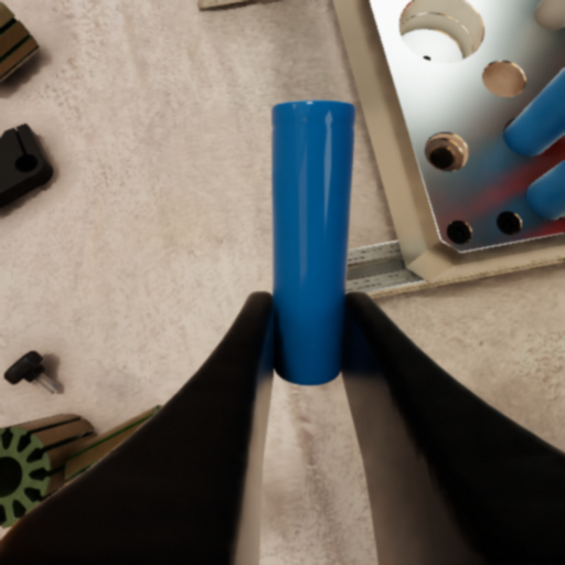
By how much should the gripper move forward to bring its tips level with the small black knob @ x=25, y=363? 58 millimetres
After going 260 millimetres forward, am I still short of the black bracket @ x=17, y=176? no
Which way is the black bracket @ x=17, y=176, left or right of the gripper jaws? left
